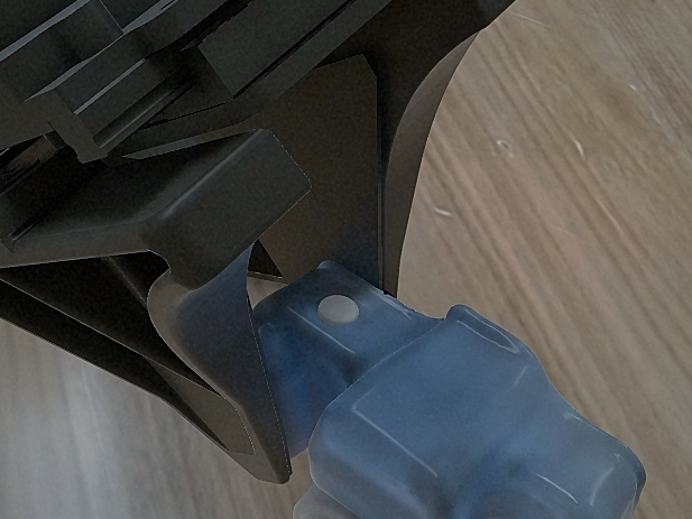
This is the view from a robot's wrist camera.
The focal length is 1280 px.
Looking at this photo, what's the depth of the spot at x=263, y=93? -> I'd estimate 159 millimeters.
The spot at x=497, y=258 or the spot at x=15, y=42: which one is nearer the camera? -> That's the spot at x=15, y=42.
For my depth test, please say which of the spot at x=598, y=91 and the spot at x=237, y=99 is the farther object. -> The spot at x=598, y=91 is deeper.
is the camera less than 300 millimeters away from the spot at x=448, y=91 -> Nope
